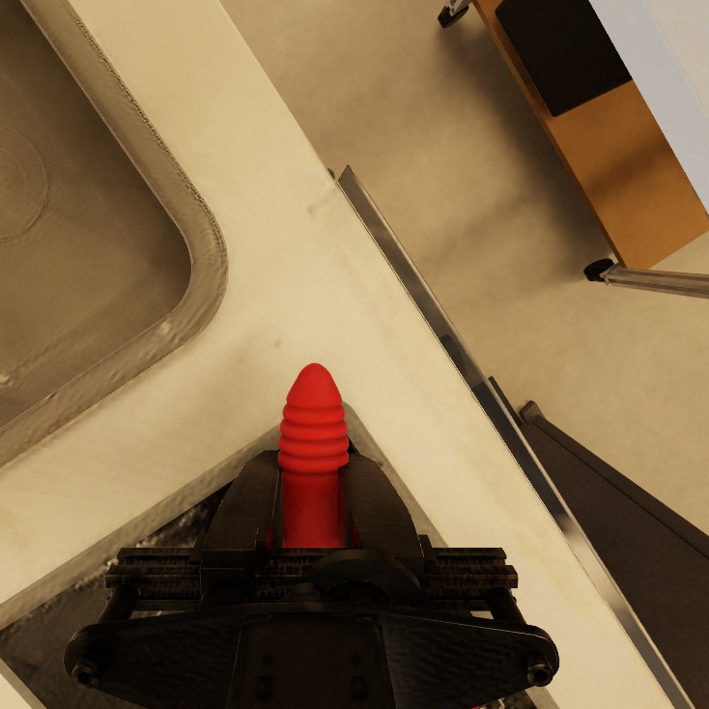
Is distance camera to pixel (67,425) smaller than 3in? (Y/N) N
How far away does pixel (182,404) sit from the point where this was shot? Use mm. Estimated at 191mm.
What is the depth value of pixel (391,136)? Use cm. Looks like 66.8cm.
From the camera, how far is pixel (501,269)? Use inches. Maybe 29.1in.
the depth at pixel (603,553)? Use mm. Around 554mm.
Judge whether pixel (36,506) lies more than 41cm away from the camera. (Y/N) N
